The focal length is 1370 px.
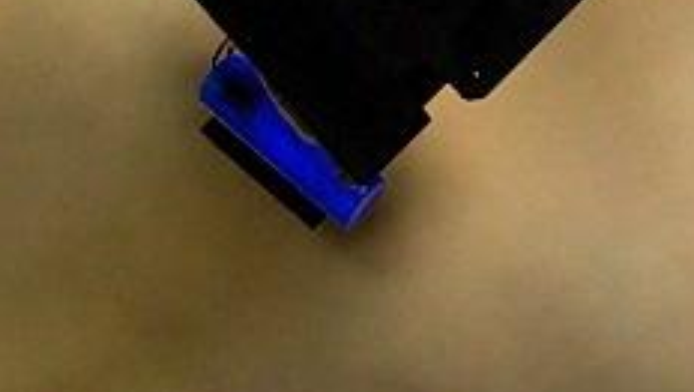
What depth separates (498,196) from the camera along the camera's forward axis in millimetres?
403

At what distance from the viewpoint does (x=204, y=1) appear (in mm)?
258

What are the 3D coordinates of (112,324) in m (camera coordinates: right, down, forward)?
(-0.065, 0.035, 0.383)

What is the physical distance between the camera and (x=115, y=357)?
379 mm

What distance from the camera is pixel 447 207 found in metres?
0.40

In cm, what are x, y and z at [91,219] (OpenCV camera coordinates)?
(-7.3, 0.7, 39.4)

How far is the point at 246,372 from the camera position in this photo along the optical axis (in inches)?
14.93

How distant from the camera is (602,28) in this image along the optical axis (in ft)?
1.40

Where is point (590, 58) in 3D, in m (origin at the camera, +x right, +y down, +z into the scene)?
(0.075, -0.043, 0.422)

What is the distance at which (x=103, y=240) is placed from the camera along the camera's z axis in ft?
1.28

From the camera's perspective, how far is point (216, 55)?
401mm

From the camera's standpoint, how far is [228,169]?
402 millimetres
